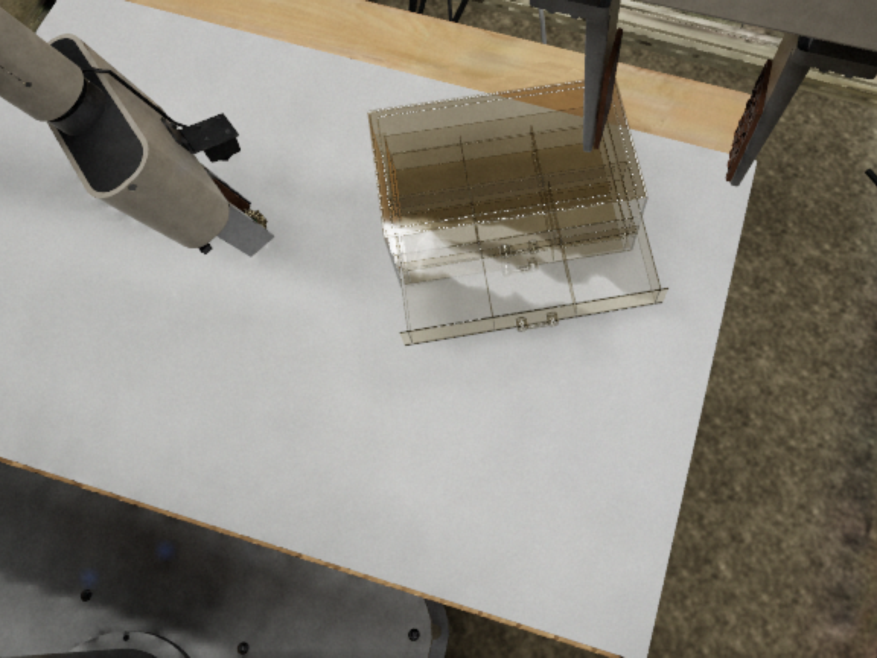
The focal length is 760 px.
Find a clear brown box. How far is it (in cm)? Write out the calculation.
Pixel: (526, 200)
Edges: (382, 229), (646, 192)
Size in the image = √((646 - 382)² + (229 - 192)²) = 267 px
True size ≈ 23.1 cm
Distance = focal length × true size / size in the image = 760 × 23.1 / 267 = 65.8 cm
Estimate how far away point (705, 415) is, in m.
1.291
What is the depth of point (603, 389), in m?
0.701
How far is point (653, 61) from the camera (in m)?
1.558
